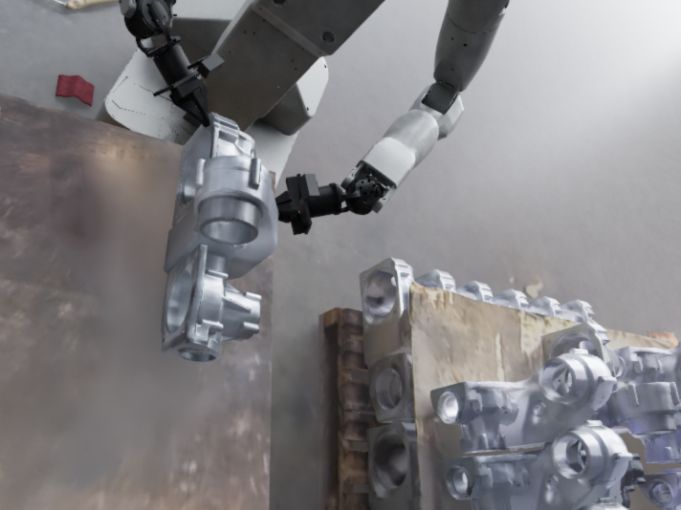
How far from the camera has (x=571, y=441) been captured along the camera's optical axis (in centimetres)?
153.6

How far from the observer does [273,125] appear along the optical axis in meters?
1.91

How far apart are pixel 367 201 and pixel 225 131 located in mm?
303

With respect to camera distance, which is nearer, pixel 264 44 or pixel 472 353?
pixel 264 44

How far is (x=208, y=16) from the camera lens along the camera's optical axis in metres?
1.69

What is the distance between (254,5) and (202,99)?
250mm

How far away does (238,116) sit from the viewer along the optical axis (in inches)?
65.48

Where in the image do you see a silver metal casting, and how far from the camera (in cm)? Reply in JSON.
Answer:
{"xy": [240, 229], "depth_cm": 113.4}

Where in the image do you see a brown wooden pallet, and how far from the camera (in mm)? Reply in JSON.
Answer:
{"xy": [334, 498], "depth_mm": 1814}

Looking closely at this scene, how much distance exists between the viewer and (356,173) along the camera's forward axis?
52.09 inches

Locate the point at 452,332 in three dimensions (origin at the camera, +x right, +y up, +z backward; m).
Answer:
(0.290, -0.202, -1.742)

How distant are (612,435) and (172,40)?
1.21m

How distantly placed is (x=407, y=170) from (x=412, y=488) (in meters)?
0.84

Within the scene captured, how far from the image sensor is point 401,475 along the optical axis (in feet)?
6.08

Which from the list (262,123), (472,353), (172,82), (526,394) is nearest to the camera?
(172,82)

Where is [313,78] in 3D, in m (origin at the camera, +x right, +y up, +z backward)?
(-0.078, 0.495, -1.877)

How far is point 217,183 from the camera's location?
1.06 m

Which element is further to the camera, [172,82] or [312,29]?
[312,29]

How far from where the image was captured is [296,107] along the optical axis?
1.83 m
